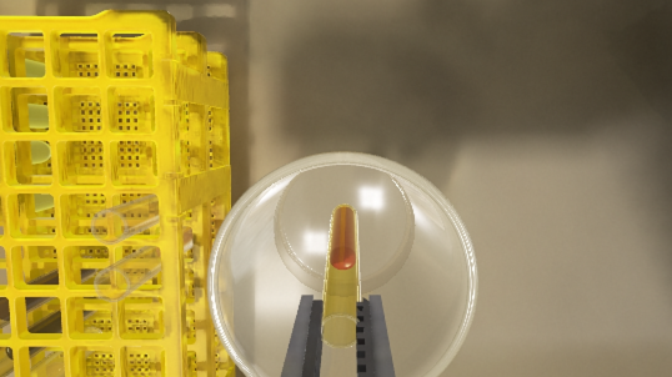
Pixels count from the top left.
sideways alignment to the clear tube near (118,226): Left: 0.084 m.
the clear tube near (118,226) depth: 0.135 m.
